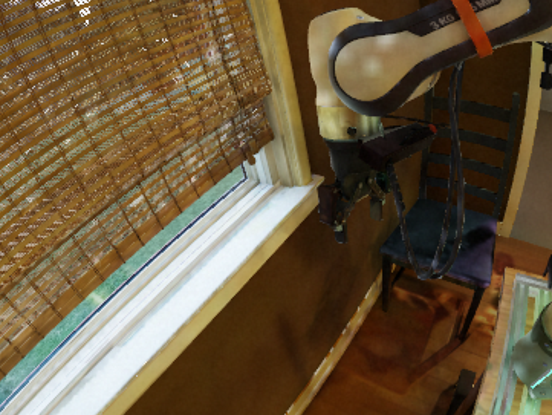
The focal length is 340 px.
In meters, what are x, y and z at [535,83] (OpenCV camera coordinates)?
(1.239, -0.616, 1.238)

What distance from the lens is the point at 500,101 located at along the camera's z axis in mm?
1430

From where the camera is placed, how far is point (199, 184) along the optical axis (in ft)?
2.229

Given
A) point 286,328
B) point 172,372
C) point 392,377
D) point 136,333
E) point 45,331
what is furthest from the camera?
point 392,377

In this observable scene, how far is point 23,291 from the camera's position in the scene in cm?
42.7

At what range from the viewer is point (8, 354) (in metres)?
0.403

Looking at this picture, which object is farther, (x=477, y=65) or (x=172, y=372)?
(x=477, y=65)

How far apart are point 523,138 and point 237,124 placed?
5.085 ft

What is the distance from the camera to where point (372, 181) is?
0.516 meters

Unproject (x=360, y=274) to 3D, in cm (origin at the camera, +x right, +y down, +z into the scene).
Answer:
(37.6, 29.9, 147.6)

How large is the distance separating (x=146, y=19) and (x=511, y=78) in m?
1.639

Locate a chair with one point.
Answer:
[480,238]

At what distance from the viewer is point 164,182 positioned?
0.617m

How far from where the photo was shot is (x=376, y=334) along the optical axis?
1.543 m

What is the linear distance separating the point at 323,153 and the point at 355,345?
40.05 inches

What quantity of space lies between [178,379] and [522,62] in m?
1.860

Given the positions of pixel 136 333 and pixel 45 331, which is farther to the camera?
pixel 136 333

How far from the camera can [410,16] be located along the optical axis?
26.6 cm
